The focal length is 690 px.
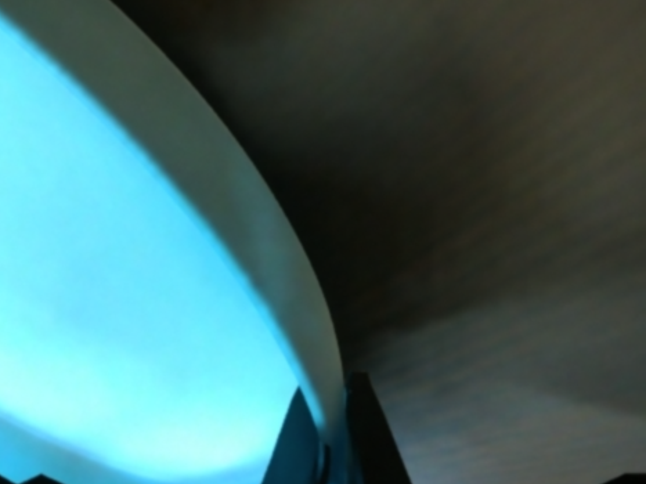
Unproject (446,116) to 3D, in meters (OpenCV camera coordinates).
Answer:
(0.016, -0.016, 0.090)

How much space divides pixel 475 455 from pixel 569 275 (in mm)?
55

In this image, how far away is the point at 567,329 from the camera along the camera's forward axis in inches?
4.14

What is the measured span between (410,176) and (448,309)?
26 mm

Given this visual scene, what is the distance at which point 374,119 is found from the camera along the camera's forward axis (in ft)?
0.310

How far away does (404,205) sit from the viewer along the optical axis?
0.336 ft

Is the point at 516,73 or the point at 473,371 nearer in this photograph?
the point at 516,73

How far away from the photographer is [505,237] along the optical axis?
9.9 cm

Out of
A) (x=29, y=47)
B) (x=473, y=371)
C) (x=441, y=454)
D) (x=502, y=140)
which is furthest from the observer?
(x=441, y=454)

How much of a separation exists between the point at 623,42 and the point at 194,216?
0.165 feet

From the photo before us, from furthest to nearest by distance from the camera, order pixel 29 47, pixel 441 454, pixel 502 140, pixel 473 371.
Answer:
pixel 441 454, pixel 473 371, pixel 502 140, pixel 29 47

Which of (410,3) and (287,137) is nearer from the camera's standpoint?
(410,3)

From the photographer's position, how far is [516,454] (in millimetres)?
132

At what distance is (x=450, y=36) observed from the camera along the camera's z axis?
0.269ft

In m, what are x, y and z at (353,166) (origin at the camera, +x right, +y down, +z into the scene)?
(0.004, -0.011, 0.102)

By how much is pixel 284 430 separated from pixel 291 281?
2.5 cm

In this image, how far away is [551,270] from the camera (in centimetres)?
9.9

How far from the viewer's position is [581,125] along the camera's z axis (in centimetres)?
8.2

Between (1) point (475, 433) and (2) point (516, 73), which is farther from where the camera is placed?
(1) point (475, 433)

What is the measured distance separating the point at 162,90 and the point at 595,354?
0.245 feet

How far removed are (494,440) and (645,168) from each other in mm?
68

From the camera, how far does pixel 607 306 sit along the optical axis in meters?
0.099

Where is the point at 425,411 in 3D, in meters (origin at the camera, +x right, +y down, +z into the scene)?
(0.020, 0.033, 0.135)
